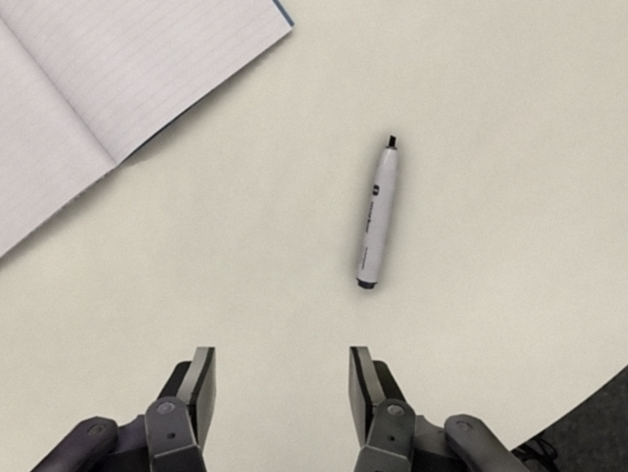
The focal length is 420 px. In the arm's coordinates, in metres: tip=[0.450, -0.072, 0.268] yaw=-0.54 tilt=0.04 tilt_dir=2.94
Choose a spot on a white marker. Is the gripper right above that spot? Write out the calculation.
White marker: at (373, 261)
Spot straight below the gripper: (291, 246)
Gap right in the picture ≈ 0.063 m
Gap up in the picture ≈ -0.006 m
Picture right, in the arm's axes = (cos(yaw), sin(yaw)) = (cos(-0.54), sin(-0.54)) = (0.858, -0.514)
Picture up, in the arm's axes = (-sin(yaw), cos(yaw)) = (0.514, 0.858)
Move = gap right × picture right + gap up × picture up = 0.063 × (0.858, -0.514) + (-0.006) × (0.514, 0.858) = (0.051, -0.038) m
New position = tip + move = (0.450, -0.072) + (0.051, -0.038) = (0.501, -0.110) m
Distance to move = √(0.051² + (-0.038)²) = 0.064 m
Lined up (within 0.02 m)? 0.064 ≥ 0.02, so no
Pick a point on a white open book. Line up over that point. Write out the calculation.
White open book: at (26, 54)
Spot straight below the gripper: (291, 246)
Gap right in the picture ≈ -0.205 m
Gap up in the picture ≈ 0.152 m
Picture right, in the arm's axes = (cos(yaw), sin(yaw)) = (cos(-0.54), sin(-0.54)) = (0.858, -0.514)
Picture up, in the arm's axes = (-sin(yaw), cos(yaw)) = (0.514, 0.858)
Move = gap right × picture right + gap up × picture up = -0.205 × (0.858, -0.514) + 0.152 × (0.514, 0.858) = (-0.098, 0.236) m
New position = tip + move = (0.450, -0.072) + (-0.098, 0.236) = (0.352, 0.164) m
Distance to move = √((-0.098)² + 0.236²) = 0.256 m
Already lined up (within 0.02 m)? 0.256 ≥ 0.02, so no
